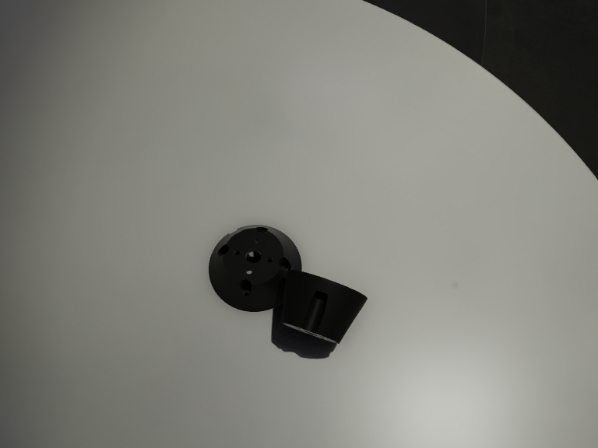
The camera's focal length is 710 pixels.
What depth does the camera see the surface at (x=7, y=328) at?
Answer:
About 54.3 centimeters from the camera.
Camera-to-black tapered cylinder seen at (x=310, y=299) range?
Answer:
Roughly 49.7 centimeters.
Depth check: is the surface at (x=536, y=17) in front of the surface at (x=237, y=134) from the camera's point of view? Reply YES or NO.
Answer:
NO
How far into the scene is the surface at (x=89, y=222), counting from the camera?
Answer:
Somewhere near 58.0 centimeters.
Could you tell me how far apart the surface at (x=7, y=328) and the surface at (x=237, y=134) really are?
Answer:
About 24.4 centimeters.
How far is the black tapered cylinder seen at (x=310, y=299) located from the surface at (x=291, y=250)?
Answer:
I get 7.0 centimeters.
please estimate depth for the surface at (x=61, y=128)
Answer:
Somewhere near 61.8 centimeters.
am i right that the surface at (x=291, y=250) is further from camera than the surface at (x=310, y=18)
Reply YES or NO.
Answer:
NO
